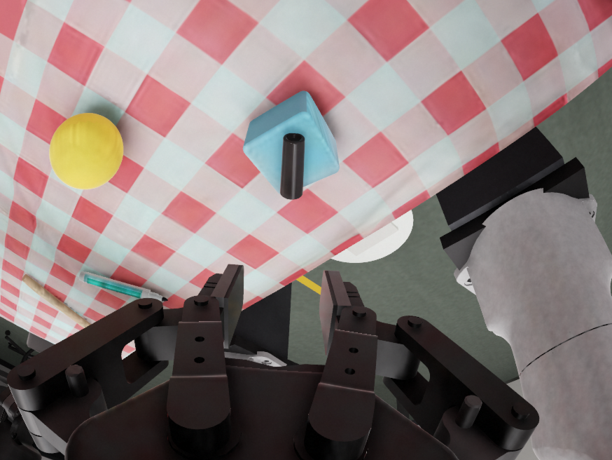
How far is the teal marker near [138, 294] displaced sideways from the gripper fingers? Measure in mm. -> 191 millimetres to the left
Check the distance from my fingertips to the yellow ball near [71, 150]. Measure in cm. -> ~18.3 centimetres
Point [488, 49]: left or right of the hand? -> right
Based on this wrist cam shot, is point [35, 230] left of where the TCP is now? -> yes
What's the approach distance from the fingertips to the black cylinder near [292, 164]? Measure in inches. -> ~3.3 inches
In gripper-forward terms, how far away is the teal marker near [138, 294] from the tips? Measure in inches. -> ~9.3 inches
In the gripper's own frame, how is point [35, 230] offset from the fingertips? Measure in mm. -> 316 millimetres to the left, 31 millimetres down, 197 millimetres forward
